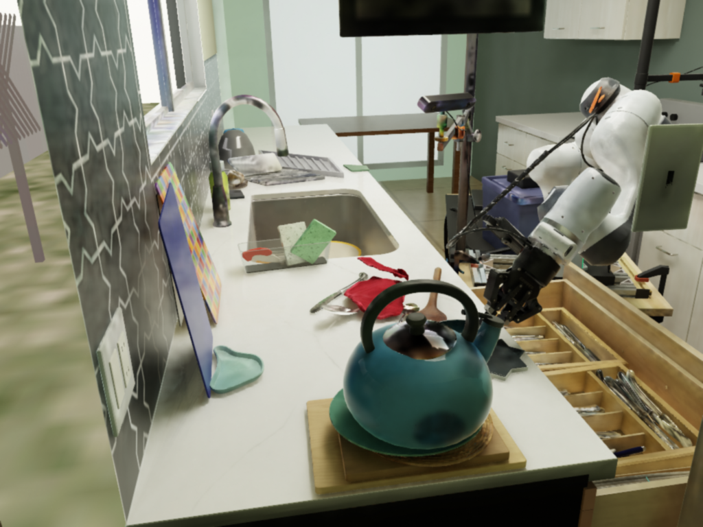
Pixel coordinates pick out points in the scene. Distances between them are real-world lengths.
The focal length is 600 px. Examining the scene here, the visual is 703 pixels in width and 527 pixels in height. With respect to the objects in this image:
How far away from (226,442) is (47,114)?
0.517 m

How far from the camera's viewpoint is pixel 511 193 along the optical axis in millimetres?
1985

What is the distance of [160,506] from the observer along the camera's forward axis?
756 mm

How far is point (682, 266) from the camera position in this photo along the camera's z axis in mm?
2364

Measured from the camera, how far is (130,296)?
0.847 metres

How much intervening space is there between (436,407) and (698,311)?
6.518 ft

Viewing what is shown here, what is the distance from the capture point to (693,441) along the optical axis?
1084mm

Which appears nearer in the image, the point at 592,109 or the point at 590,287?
the point at 592,109

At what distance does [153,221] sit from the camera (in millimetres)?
1071

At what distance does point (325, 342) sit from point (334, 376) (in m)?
0.122

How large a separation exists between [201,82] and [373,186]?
92.7 centimetres

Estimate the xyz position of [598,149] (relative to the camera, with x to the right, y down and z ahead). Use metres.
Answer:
(0.521, -0.241, 1.252)

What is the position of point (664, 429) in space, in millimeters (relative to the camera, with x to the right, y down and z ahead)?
(604, 320, 1148)

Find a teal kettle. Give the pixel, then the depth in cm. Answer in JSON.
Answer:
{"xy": [422, 394], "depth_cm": 74.2}

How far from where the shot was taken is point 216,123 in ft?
5.712

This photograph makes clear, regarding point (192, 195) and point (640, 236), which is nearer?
point (192, 195)

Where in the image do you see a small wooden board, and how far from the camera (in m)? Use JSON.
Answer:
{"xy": [365, 464], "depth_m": 0.780}

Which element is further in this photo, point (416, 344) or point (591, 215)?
point (591, 215)

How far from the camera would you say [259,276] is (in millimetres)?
1464
